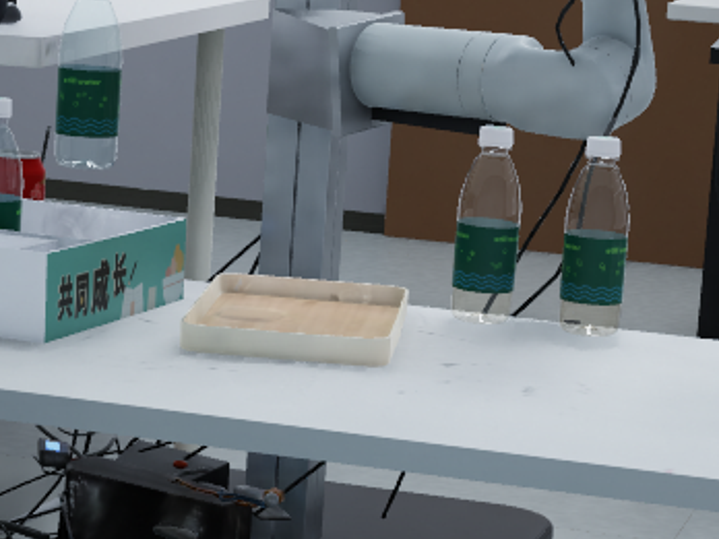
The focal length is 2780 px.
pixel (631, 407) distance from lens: 2.32 m
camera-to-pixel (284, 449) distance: 2.17 m
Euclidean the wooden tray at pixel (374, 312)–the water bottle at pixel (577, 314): 0.19 m
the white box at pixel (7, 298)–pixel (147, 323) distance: 0.17 m
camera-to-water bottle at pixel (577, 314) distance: 2.63 m
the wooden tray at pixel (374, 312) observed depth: 2.66 m
